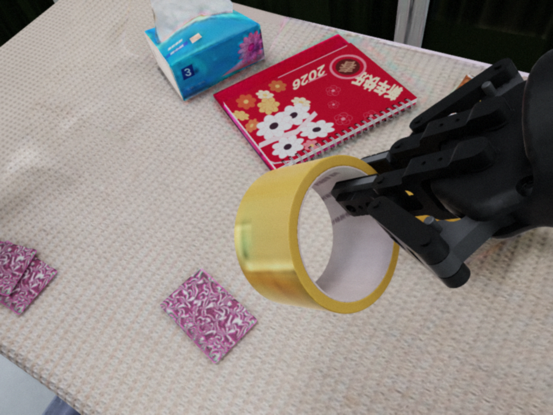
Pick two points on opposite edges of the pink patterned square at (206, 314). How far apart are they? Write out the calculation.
Real span ≈ 5.7 cm
Opposite edges: (187, 334), (228, 293)
Span in the image = √((228 − 187)² + (334 − 293)²) = 58 px
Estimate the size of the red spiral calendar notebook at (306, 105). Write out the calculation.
Real span ≈ 20.9 cm
Opposite edges: (244, 136), (382, 69)
Span in the image = √((382 − 244)² + (136 − 69)²) = 153 px
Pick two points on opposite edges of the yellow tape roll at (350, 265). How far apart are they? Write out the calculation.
Real span ≈ 8.1 cm
Opposite edges: (297, 163), (332, 312)
Span in the image = √((332 − 297)² + (312 − 163)²) = 153 px
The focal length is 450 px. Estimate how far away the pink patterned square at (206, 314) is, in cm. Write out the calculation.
Depth = focal length × real span / span in the image = 450 × 5.7 / 58 = 44.2 cm
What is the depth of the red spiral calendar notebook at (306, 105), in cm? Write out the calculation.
Depth = focal length × real span / span in the image = 450 × 20.9 / 153 = 61.5 cm
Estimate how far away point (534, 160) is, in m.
0.16
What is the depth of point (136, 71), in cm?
67.5
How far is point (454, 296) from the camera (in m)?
0.44
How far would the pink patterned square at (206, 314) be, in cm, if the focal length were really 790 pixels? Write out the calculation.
Depth = focal length × real span / span in the image = 790 × 5.7 / 58 = 77.6 cm
